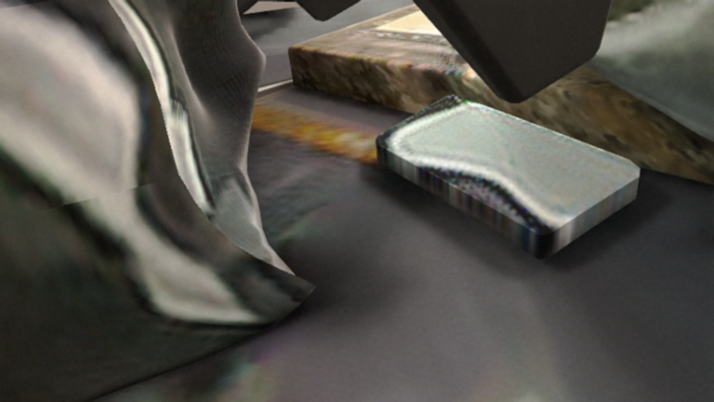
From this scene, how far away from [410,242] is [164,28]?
0.069 metres

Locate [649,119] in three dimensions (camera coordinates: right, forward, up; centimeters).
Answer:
(6.6, 12.2, 1.8)

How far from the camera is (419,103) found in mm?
172

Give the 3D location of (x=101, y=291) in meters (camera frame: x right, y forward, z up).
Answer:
(-0.039, 0.083, -0.014)

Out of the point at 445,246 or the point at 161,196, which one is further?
the point at 445,246

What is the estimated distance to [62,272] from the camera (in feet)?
0.268

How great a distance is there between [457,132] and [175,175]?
0.074 m

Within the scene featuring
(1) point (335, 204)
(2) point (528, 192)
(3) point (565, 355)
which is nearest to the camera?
(3) point (565, 355)

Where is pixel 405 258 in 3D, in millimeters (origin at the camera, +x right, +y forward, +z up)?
(10, 108, -11)

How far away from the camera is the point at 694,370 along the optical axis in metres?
0.077

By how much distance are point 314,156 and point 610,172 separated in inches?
3.08

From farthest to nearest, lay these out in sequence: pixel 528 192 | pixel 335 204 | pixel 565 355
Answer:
pixel 335 204 > pixel 528 192 > pixel 565 355

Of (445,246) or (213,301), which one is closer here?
(213,301)

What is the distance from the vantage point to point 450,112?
14.8 cm

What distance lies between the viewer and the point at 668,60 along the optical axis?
10.3 cm

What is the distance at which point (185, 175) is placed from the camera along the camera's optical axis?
0.329 ft

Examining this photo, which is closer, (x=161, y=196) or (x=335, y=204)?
(x=161, y=196)

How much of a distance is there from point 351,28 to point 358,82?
0.156 feet

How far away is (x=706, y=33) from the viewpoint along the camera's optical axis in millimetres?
92

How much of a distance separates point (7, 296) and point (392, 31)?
16.7cm

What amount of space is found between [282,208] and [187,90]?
3.5cm

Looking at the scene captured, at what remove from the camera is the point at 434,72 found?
16.3 cm

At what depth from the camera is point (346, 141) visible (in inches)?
6.37
